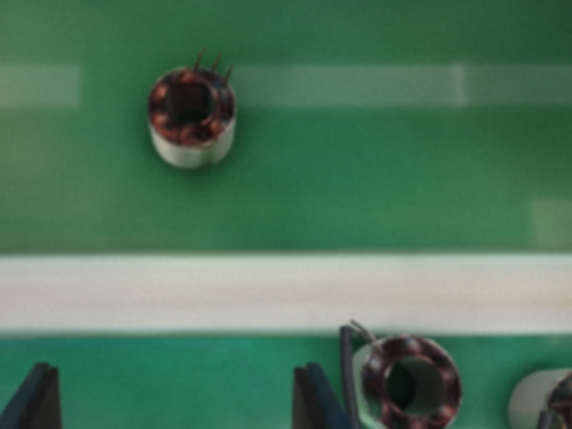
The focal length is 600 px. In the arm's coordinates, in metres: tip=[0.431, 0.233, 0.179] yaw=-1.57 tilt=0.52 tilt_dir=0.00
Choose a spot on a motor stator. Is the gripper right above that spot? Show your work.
Motor stator: at (218, 129)
Going straight down, the gripper lands at: (189, 402)
Offset right in the image ≈ 0.015 m
Offset up in the image ≈ 0.129 m
Image right, in the arm's axes = (cos(yaw), sin(yaw)) = (cos(-1.57), sin(-1.57)) = (0.001, -1.000)
Image up, in the arm's axes = (-sin(yaw), cos(yaw)) = (1.000, 0.001)
Move = offset right · image right + offset up · image up = 0.015 · (0.001, -1.000) + 0.129 · (1.000, 0.001) = (0.129, -0.015) m
New position = tip + move = (0.431, 0.233) + (0.129, -0.015) = (0.560, 0.218) m
Length of the move = √(0.129² + (-0.015)²) = 0.130 m
Lined up (within 0.02 m)? 0.130 ≥ 0.02, so no
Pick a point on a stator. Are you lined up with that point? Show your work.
Stator: at (432, 419)
Going straight down, the gripper lands at: (189, 402)
Offset right in the image ≈ 0.107 m
Offset up in the image ≈ -0.007 m
Image right, in the arm's axes = (cos(yaw), sin(yaw)) = (cos(-1.57), sin(-1.57)) = (0.001, -1.000)
Image up, in the arm's axes = (-sin(yaw), cos(yaw)) = (1.000, 0.001)
Move = offset right · image right + offset up · image up = 0.107 · (0.001, -1.000) + (-0.007) · (1.000, 0.001) = (-0.007, -0.107) m
New position = tip + move = (0.431, 0.233) + (-0.007, -0.107) = (0.424, 0.126) m
Length of the move = √((-0.007)² + (-0.107)²) = 0.107 m
Lined up (within 0.02 m)? 0.107 ≥ 0.02, so no
